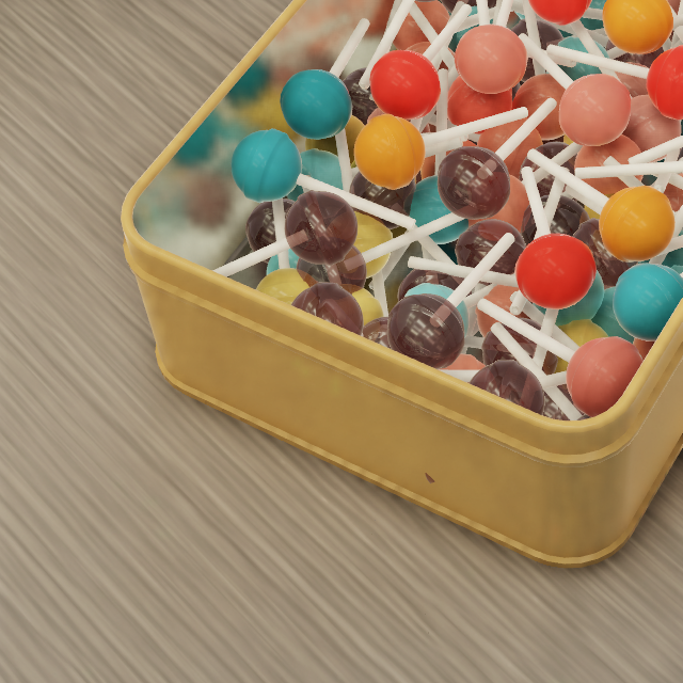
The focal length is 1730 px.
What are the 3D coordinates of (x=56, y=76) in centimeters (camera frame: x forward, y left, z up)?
(44.6, 7.4, 6.9)

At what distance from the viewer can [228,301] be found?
340mm

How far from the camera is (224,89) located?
368 millimetres

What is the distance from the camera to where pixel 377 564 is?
13.88 inches

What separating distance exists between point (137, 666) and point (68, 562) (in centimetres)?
2.9

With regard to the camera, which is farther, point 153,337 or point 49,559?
point 153,337

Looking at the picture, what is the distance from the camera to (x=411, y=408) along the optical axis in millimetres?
331

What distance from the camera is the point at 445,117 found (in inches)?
15.61

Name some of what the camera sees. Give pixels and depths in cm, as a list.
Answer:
- amber lollipop [638, 234]: 35.0 cm
- red lollipop [665, 80]: 37.3 cm
- dark purple lollipop [430, 322]: 33.9 cm
- pink lollipop [495, 53]: 38.2 cm

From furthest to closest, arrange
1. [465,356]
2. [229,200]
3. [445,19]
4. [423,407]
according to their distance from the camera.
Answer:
[445,19]
[229,200]
[465,356]
[423,407]

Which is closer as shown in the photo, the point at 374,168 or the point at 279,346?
the point at 279,346

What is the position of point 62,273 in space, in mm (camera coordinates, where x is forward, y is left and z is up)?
(407, 66, 16)

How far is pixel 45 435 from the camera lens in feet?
1.245

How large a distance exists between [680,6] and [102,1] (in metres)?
0.153

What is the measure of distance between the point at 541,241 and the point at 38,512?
0.396ft

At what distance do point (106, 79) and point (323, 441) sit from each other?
0.133m

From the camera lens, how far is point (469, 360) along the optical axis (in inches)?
14.00

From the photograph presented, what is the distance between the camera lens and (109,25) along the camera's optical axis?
1.496 feet
